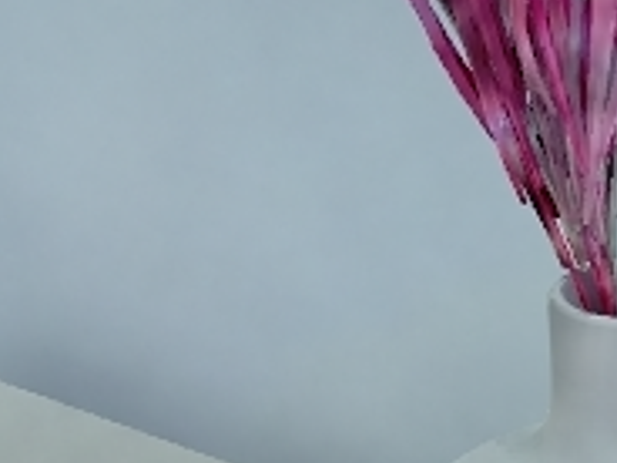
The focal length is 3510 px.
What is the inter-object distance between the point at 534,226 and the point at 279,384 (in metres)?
0.083

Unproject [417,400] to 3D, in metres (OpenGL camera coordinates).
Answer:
(0.021, -0.033, -0.686)

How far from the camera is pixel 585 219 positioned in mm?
500

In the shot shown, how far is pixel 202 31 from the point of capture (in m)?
0.697

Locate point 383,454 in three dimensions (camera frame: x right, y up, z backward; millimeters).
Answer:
(15, -44, -697)

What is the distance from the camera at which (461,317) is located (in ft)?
2.202

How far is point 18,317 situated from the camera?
2.501ft

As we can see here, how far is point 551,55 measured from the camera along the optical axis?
489mm

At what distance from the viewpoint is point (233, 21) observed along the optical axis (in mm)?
690

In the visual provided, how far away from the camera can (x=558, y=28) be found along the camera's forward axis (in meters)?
0.488

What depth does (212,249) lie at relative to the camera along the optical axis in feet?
2.341

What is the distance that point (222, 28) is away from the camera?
693mm

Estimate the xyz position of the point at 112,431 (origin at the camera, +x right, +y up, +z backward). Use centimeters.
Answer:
(-3.9, -4.0, -70.0)

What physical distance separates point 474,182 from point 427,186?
0.47 inches
